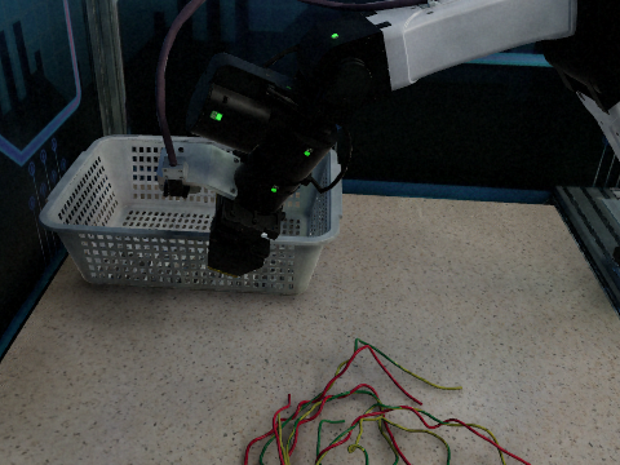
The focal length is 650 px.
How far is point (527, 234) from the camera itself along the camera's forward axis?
96.0 cm

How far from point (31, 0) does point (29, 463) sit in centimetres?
53.5

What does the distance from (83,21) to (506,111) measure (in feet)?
2.164

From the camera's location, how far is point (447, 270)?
34.32 inches

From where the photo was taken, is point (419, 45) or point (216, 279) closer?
point (419, 45)

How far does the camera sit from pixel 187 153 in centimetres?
62.9

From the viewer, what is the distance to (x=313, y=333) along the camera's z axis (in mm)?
750

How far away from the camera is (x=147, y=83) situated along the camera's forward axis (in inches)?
40.60

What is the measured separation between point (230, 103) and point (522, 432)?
1.376ft

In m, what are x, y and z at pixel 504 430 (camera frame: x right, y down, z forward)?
(0.189, 0.193, 0.643)

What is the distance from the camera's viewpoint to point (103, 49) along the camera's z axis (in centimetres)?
97.2

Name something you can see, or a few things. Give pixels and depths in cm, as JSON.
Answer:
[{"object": "white basket", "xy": [311, 240], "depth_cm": 71.9}]

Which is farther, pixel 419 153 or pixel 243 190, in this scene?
pixel 419 153

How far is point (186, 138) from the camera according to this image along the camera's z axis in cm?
93.5

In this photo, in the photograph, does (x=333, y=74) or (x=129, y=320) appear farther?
(x=129, y=320)

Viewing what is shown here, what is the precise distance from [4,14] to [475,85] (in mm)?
670

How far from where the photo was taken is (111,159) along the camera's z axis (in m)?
0.934

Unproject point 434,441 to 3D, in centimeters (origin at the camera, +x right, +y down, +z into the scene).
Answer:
(11.9, 19.9, 62.7)
